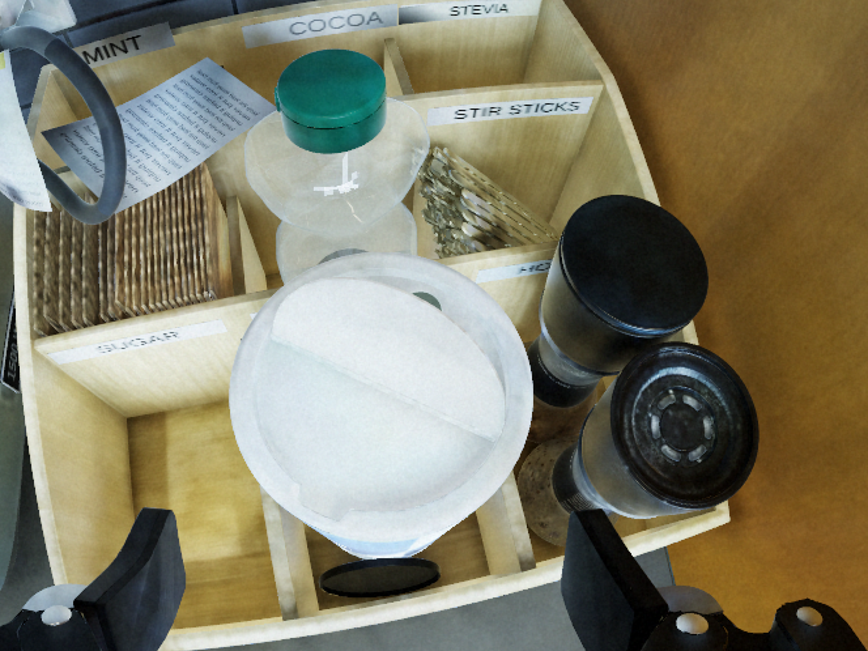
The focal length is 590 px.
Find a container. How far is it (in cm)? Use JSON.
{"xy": [361, 171], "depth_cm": 20.5}
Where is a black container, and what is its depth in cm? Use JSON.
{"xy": [643, 441], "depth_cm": 17.9}
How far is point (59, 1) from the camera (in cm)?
25.1
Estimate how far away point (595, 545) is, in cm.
10.2
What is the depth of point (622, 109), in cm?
25.4
